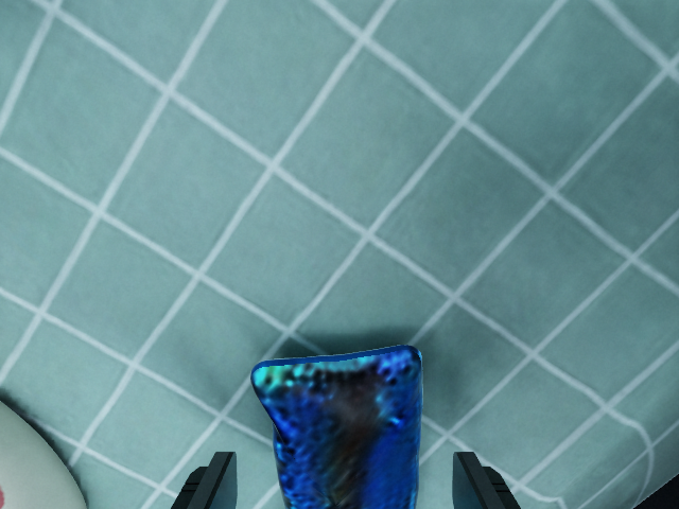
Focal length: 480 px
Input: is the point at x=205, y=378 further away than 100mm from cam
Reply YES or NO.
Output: YES
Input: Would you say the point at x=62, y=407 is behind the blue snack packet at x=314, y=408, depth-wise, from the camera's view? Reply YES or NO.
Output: YES
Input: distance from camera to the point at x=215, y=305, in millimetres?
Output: I'd say 177mm.
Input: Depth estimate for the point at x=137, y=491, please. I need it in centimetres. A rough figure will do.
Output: Roughly 21cm.
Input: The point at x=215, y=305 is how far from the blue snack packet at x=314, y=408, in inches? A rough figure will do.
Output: Close to 2in.
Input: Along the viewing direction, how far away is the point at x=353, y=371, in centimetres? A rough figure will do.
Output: It's 16cm away.
